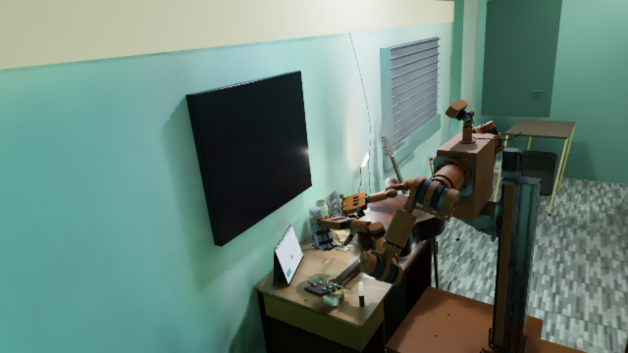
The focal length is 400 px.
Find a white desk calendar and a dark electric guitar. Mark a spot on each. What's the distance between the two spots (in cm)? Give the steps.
White desk calendar: pixel (293, 255), depth ≈ 208.7 cm
Dark electric guitar: pixel (398, 174), depth ≈ 301.0 cm
Difference across the image ≈ 85.4 cm
Depth difference = 301.0 - 208.7 = 92.3 cm
Distance = √(difference across the image² + depth difference²) = √(85.4² + 92.3²) = 125.7 cm
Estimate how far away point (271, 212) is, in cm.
197.3
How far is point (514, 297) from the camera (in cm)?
173.3
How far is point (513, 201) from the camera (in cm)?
165.1
